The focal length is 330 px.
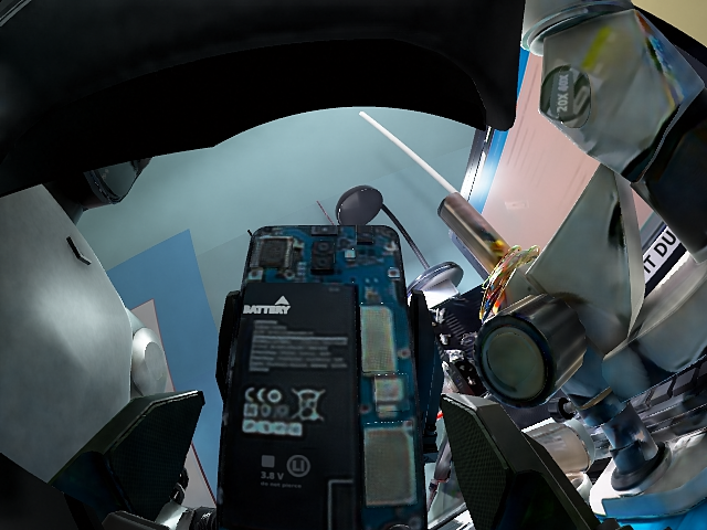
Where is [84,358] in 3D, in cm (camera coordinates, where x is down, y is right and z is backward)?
(5.1, -14.6, -13.1)

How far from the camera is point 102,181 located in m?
0.215

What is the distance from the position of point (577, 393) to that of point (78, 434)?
0.899ft

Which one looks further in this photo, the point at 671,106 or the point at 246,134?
the point at 246,134

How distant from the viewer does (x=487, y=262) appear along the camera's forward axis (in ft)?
0.696

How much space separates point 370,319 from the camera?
0.433 feet

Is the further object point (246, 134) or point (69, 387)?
point (246, 134)

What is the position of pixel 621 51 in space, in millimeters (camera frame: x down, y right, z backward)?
(-87, 109, -81)

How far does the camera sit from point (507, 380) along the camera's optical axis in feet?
0.458

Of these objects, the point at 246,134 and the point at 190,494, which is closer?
the point at 190,494

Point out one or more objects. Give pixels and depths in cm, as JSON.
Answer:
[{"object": "disassembled phone chassis", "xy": [337, 290], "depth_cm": 13.9}, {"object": "desk lamp", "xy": [362, 197], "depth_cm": 48.6}]

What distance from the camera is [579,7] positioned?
0.083 m

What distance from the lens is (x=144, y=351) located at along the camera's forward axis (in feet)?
0.811

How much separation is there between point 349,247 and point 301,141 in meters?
0.885

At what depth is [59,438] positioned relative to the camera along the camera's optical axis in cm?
9.5

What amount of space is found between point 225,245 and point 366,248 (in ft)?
2.096

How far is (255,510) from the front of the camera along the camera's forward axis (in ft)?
0.282

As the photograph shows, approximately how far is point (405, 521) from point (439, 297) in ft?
1.357
